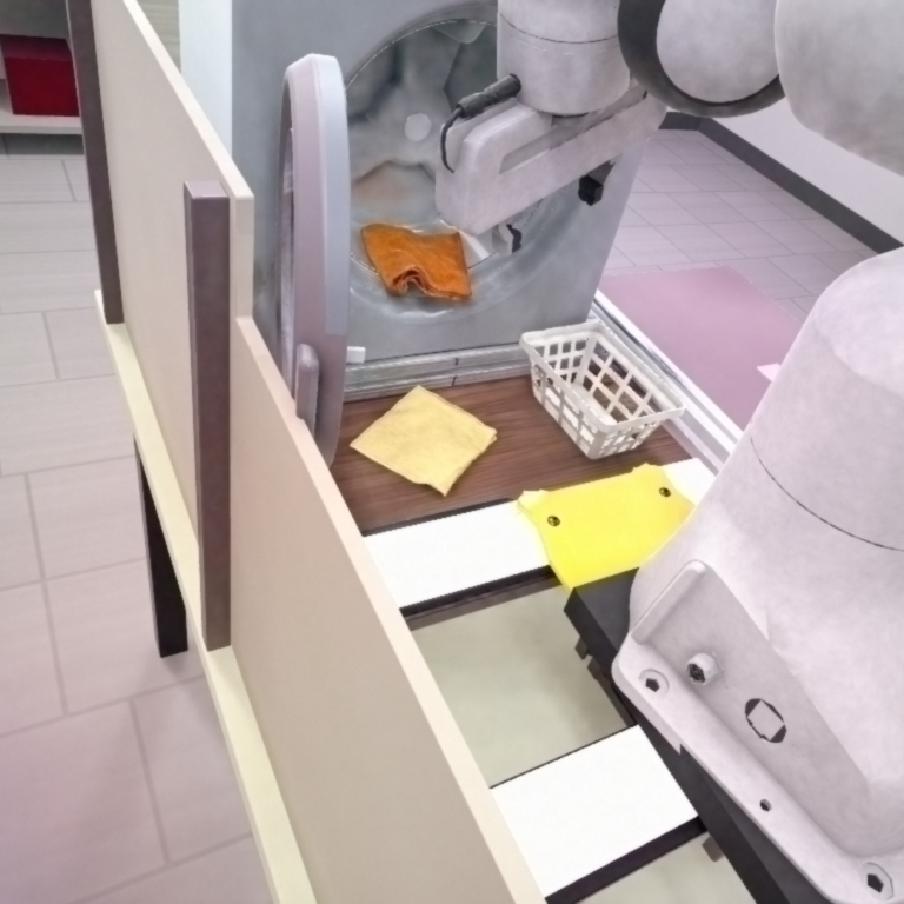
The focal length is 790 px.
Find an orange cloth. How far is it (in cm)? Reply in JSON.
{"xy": [392, 243], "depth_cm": 74.8}
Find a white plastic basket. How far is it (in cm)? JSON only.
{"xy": [591, 416], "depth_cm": 71.8}
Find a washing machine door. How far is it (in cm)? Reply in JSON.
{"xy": [307, 181], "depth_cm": 38.3}
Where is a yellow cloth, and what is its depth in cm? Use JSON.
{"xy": [406, 439], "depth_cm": 72.0}
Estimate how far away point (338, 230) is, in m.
0.381
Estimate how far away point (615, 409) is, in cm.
83.8
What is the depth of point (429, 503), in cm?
67.6
